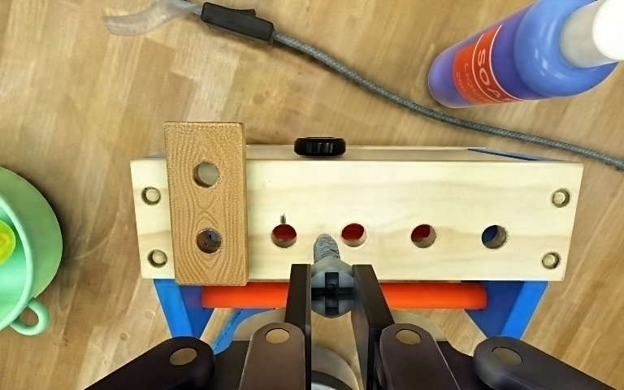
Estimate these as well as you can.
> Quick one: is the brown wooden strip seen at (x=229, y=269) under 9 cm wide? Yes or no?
yes
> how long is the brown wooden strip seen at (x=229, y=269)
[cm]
8.9 cm
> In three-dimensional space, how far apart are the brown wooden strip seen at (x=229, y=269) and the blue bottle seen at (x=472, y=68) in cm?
18.8 cm
